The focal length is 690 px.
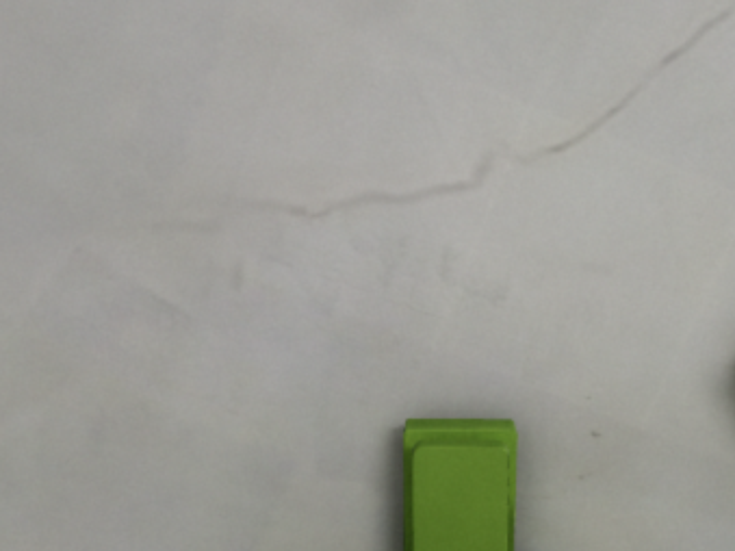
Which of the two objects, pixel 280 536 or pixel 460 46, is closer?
pixel 460 46

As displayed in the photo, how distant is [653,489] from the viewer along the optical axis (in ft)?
0.640

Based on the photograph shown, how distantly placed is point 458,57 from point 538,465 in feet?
0.385

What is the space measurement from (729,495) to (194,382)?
0.528ft

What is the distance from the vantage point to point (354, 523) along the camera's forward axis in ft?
0.681

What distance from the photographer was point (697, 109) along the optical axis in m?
0.178

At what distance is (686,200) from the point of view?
0.181 metres

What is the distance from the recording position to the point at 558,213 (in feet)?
0.611

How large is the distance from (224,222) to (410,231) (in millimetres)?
51

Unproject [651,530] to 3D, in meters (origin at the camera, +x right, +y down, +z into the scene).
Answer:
(0.085, 0.077, 0.197)

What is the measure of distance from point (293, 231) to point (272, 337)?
31 millimetres

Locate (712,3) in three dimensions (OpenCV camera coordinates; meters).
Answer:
(0.090, -0.071, 0.173)

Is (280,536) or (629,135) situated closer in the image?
(629,135)

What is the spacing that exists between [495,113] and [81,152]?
0.368 ft

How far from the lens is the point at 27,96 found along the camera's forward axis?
19.8 cm

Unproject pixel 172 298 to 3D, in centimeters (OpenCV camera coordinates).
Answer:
(-5.4, 0.7, 20.2)

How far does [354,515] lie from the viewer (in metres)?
0.207

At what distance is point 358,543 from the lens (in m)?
0.208

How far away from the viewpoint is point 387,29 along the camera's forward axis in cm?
18.4
